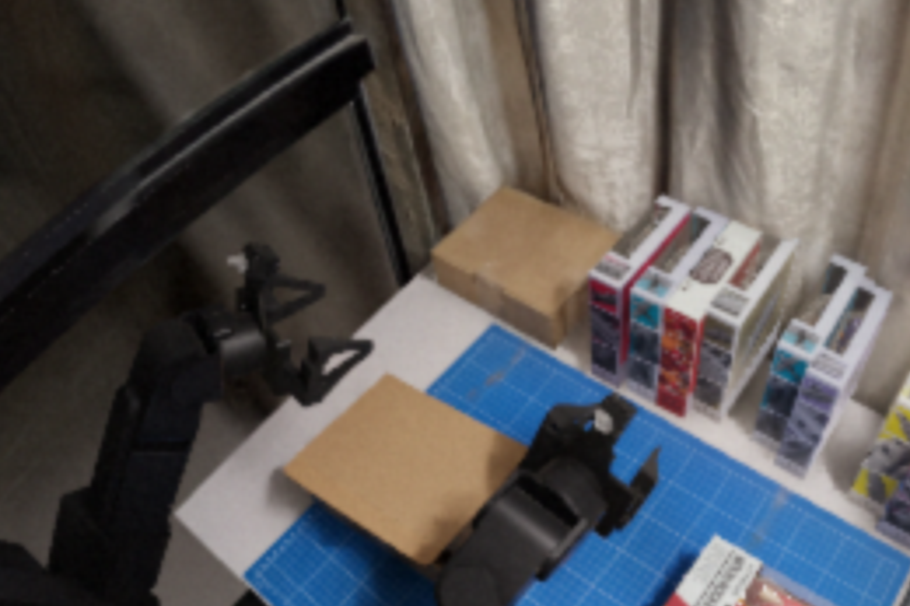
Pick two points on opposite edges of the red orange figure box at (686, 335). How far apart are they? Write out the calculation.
Actual span ≈ 22.9 cm
Opposite edges: (658, 405), (732, 221)
Apparent span = √((732 - 658)² + (405 - 221)²) = 198 px
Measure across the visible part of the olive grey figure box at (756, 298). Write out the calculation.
Actual span ≈ 21.1 cm
Opposite edges: (693, 394), (797, 238)
Apparent span = √((797 - 693)² + (394 - 238)²) = 187 px
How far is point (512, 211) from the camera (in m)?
1.044
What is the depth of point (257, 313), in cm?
68.2
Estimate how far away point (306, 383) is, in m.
0.694
